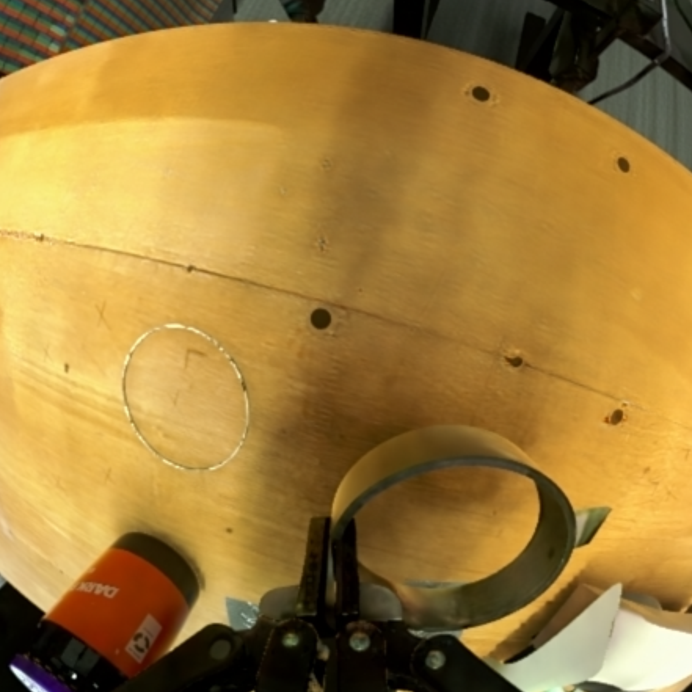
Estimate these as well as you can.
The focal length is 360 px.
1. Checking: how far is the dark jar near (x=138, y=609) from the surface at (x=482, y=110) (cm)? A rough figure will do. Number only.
30
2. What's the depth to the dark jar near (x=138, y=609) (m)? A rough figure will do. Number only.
0.13
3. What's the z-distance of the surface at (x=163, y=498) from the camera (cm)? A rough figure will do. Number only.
19
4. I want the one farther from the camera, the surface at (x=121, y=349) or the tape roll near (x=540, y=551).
surface at (x=121, y=349)
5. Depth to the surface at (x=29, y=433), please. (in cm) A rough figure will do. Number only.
20
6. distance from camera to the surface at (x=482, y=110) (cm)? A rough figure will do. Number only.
13
